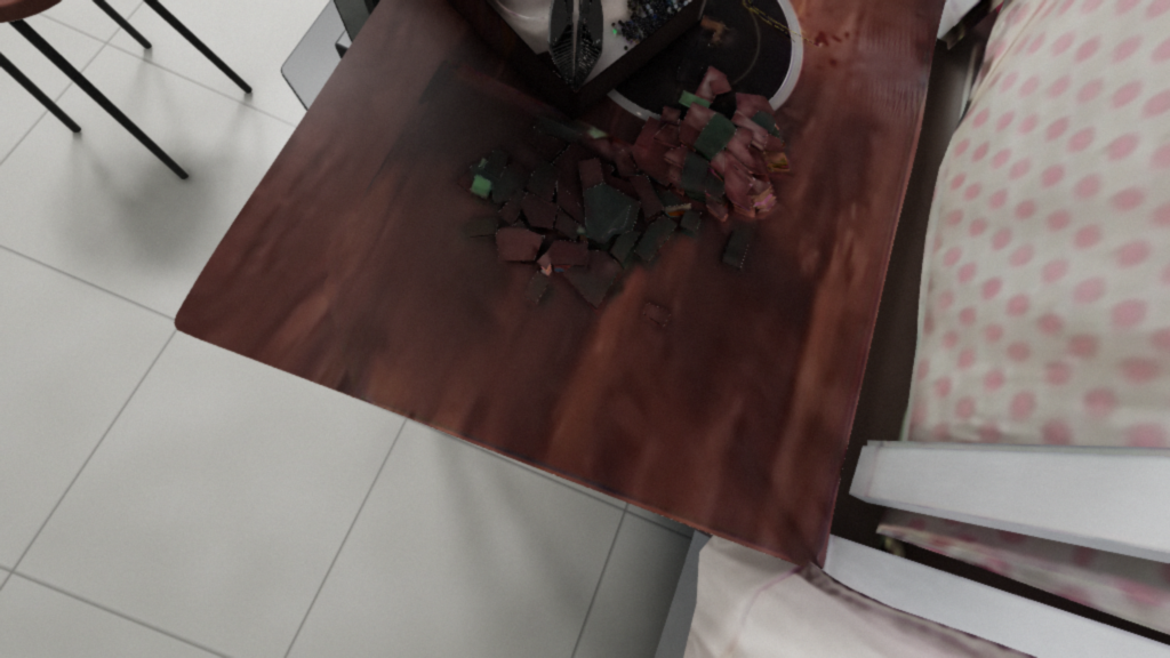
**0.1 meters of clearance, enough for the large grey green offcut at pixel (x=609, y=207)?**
Yes.

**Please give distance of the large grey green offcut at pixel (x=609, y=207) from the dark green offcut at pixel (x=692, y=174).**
0.111 meters.

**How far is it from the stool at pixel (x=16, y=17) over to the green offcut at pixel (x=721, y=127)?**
1.241 meters.

